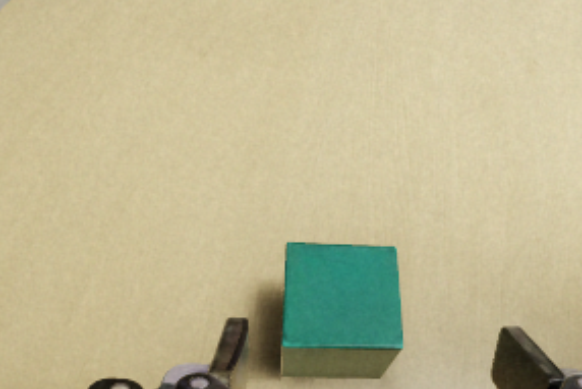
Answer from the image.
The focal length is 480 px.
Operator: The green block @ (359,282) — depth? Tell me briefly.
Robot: The green block @ (359,282) is at a depth of 20.6 cm.
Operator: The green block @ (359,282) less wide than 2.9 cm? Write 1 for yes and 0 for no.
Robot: 0
